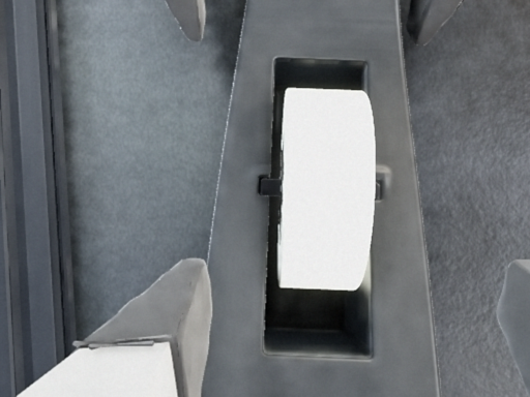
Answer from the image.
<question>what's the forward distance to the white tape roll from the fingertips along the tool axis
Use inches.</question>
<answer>roughly 0.9 inches</answer>
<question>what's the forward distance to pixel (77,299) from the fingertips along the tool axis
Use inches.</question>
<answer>roughly 2.4 inches</answer>
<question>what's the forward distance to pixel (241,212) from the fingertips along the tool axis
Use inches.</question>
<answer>roughly 1.6 inches</answer>
